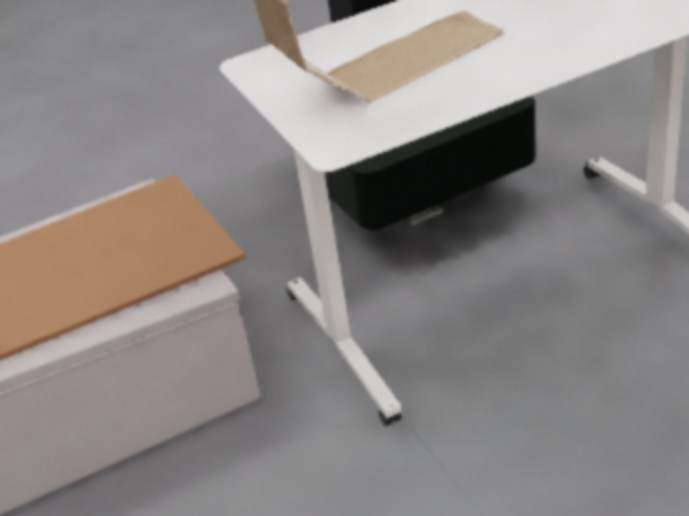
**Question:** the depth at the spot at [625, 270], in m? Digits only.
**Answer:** 2.96

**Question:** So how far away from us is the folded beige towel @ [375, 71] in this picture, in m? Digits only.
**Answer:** 2.37

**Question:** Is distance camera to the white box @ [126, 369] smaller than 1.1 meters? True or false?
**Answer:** False.

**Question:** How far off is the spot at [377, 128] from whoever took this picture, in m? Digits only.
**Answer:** 2.20

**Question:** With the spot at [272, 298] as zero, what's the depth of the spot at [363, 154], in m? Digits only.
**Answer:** -0.92

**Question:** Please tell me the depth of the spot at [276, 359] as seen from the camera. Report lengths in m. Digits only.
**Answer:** 2.84

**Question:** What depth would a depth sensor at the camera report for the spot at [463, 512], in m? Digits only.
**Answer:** 2.38

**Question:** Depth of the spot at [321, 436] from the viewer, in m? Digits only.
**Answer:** 2.60

